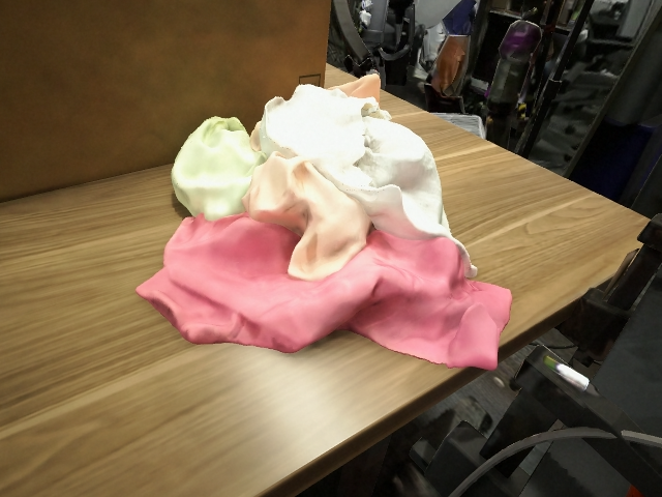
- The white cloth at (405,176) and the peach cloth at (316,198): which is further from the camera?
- The white cloth.
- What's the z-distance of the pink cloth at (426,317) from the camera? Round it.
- About 33 centimeters.
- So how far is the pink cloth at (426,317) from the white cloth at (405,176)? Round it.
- About 14 centimeters.
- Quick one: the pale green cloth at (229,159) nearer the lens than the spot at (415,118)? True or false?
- True.
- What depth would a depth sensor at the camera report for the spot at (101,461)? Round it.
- About 24 centimeters.
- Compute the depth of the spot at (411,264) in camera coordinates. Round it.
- About 34 centimeters.
